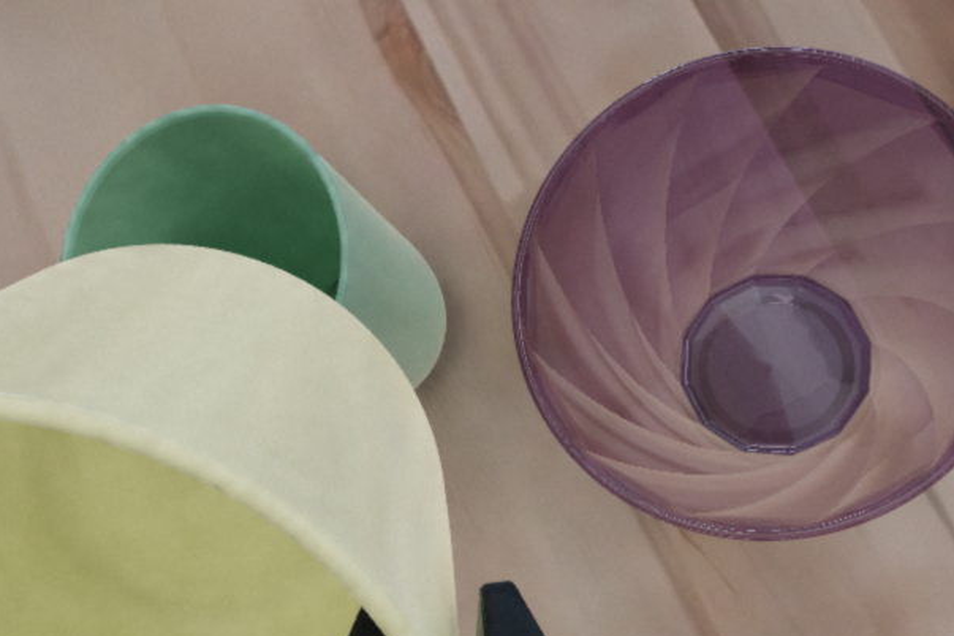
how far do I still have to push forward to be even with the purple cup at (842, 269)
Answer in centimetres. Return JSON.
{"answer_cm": 16.8}
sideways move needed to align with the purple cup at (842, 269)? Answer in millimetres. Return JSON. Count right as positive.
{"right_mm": 114}
